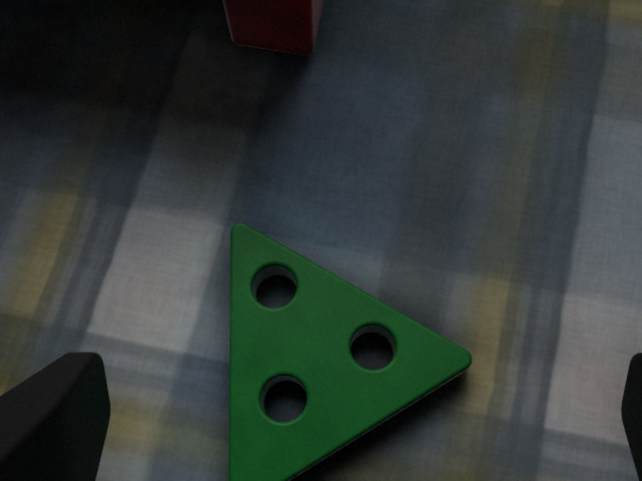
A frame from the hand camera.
Before approaching point column 34, row 6, the arm must first move seven centimetres to the left and three centimetres up.
The lateral and vertical move bringing the gripper in line with point column 34, row 82 is seven centimetres to the left and two centimetres up.
Between the green triangle and point column 599, row 260, the end effector is closest to the green triangle.
In the gripper's forward direction, the gap from the tips to point column 34, row 82 measures eight centimetres.
